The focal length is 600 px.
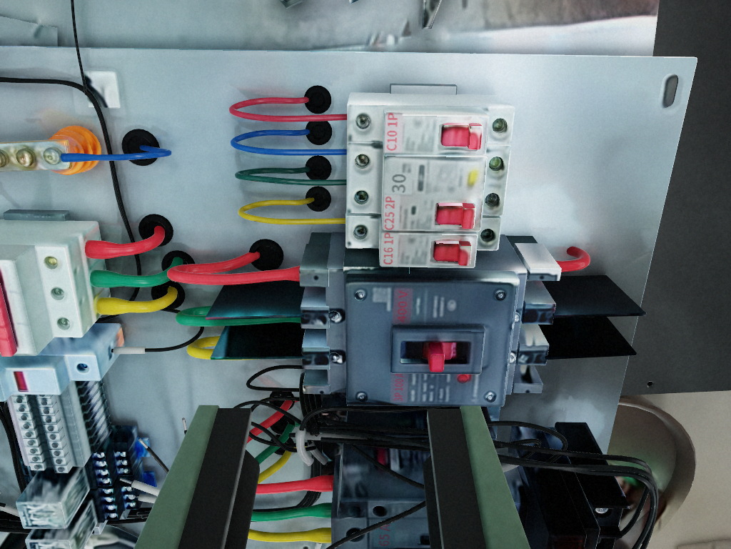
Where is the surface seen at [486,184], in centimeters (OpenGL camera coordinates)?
(5.9, 4.4, -29.2)

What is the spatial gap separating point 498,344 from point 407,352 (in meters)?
0.047

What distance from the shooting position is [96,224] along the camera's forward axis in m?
0.341

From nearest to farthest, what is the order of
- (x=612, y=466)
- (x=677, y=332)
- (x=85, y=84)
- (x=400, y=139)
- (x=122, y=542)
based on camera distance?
(x=400, y=139), (x=612, y=466), (x=85, y=84), (x=122, y=542), (x=677, y=332)

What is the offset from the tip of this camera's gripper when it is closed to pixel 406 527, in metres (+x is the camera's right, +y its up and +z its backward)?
(0.026, -0.086, -0.153)

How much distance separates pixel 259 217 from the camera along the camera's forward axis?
0.317m

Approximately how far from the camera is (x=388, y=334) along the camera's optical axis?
0.994 feet

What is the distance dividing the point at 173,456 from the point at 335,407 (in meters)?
0.166

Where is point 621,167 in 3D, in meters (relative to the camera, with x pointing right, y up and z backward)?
(0.143, 0.060, -0.333)

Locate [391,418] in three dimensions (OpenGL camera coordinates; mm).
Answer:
(15, -83, -344)

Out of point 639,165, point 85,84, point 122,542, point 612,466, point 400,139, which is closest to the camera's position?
point 400,139

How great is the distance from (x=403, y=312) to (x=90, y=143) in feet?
0.632

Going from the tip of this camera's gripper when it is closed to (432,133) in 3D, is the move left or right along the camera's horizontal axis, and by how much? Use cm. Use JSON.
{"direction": "right", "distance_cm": 3.5}

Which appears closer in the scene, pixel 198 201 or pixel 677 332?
pixel 198 201

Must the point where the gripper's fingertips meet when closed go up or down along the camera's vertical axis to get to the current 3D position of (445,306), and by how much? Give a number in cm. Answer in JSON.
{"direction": "up", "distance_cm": 2.3}

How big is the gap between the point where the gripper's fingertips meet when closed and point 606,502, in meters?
0.214

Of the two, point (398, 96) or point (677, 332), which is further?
point (677, 332)

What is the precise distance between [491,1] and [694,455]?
1.000 m

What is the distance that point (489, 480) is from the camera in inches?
4.62

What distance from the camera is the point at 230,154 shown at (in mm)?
332

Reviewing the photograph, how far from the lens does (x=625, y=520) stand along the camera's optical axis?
1153 millimetres

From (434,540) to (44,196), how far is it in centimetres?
31.1

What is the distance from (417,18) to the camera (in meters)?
0.315

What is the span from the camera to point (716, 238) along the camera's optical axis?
0.658m

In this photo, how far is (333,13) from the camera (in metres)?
0.315

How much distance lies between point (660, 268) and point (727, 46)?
235 millimetres

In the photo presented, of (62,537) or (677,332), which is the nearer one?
(62,537)
